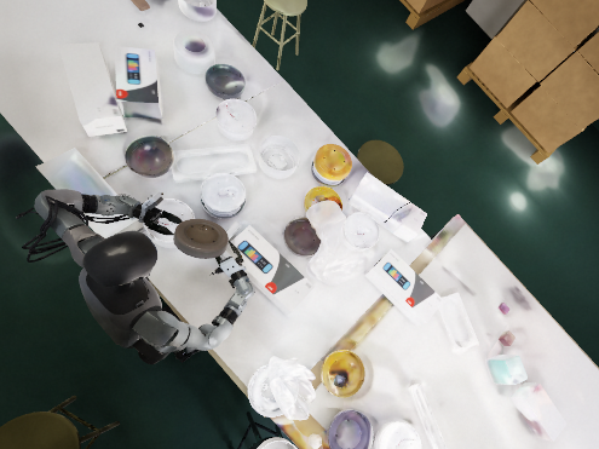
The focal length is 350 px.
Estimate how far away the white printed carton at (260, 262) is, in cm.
131.2
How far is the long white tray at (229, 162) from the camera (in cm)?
138.7
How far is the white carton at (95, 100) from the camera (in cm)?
133.7
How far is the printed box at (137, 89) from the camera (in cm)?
139.0
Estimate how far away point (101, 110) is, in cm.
130.9
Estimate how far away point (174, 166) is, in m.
1.41
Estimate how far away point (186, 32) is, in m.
1.55
